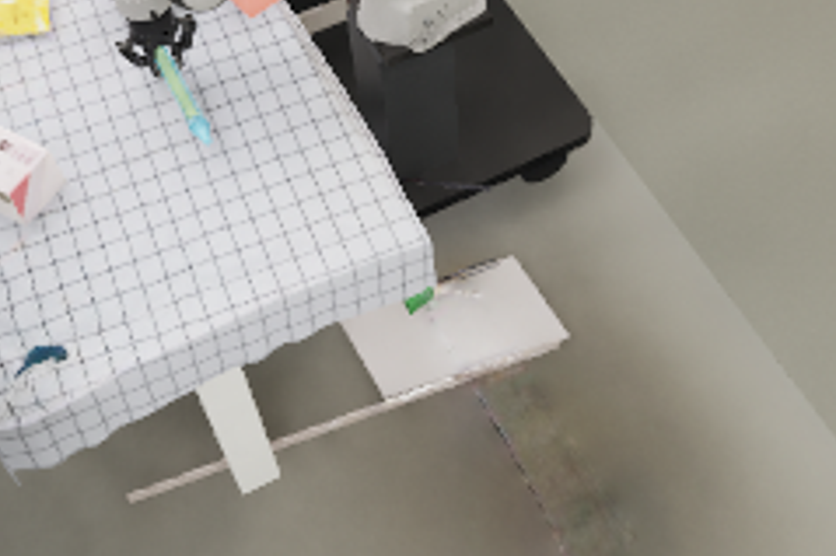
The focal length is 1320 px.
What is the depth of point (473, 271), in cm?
281.5
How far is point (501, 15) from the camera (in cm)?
305.6
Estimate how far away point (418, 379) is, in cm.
267.2
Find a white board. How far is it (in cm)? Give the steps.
Location: (508, 326)
Edge pixels: (360, 357), (541, 296)
Span in pixels = sqrt((541 - 360)^2 + (357 - 296)^2) = 191 px
Actual span ≈ 39.8 cm
Depth = focal length * actual span / span in pixels = 1320 * 39.8 / 191 = 275.1 cm
